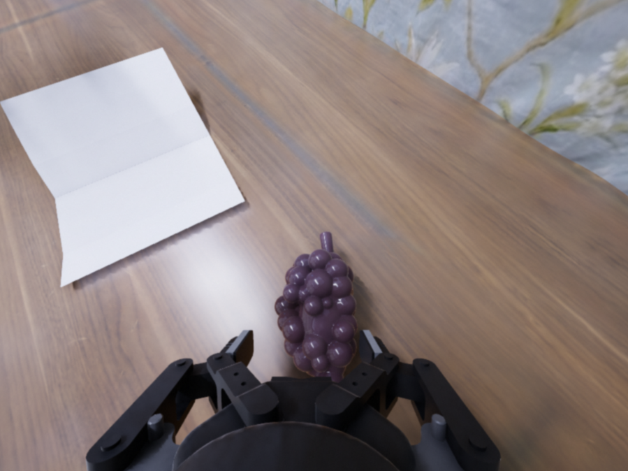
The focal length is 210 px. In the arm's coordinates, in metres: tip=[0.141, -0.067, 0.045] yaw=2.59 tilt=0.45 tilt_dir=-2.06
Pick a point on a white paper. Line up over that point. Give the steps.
White paper: at (79, 114)
Going straight down, the gripper lands at: (308, 338)
Error right in the image ≈ -0.310 m
Error up in the image ≈ 0.282 m
Image right, in the arm's axes = (cos(yaw), sin(yaw)) = (cos(2.59), sin(2.59)) = (-0.852, 0.524)
Image up, in the arm's axes = (-sin(yaw), cos(yaw)) = (-0.524, -0.852)
Move = error right * image right + error up * image up = -0.310 * (-0.852, 0.524) + 0.282 * (-0.524, -0.852) = (0.116, -0.403) m
Goal = tip + move = (0.141, -0.067) + (0.116, -0.403) = (0.257, -0.470) m
Distance to move = sqrt(0.116^2 + (-0.403)^2) = 0.419 m
Already lined up (within 0.02 m)? 0.419 >= 0.02, so no
